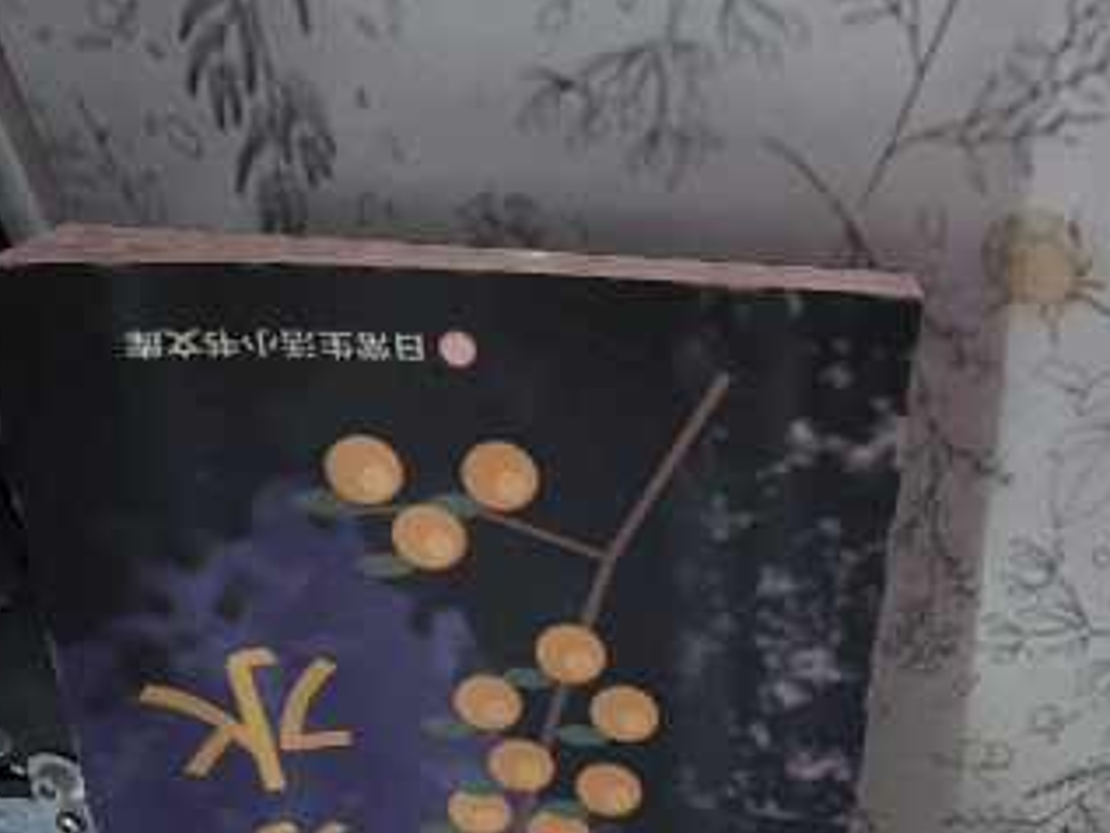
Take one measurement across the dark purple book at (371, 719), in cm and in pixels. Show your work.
True size ≈ 14.2 cm
Opposite edges: (63, 701), (864, 749)
Apparent size = √((864 − 63)² + (749 − 701)²) = 802 px
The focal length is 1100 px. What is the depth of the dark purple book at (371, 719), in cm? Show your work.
Depth = focal length × true size ÷ apparent size = 1100 × 14.2 ÷ 802 = 19.5 cm
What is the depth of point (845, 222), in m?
0.201
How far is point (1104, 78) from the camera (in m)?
0.182
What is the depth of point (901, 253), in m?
0.203
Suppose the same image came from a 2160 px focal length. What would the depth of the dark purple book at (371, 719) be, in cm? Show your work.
Depth = focal length × true size ÷ apparent size = 2160 × 14.2 ÷ 802 = 38.2 cm
